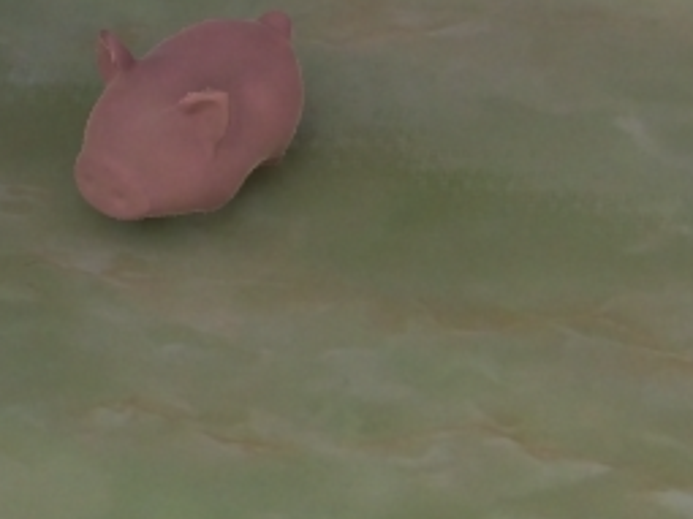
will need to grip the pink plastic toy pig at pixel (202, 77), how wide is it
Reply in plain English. To grasp the pink plastic toy pig at pixel (202, 77), the gripper must open about 4.1 cm.
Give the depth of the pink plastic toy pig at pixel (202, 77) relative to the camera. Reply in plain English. The photo places the pink plastic toy pig at pixel (202, 77) at a depth of 51.9 cm.
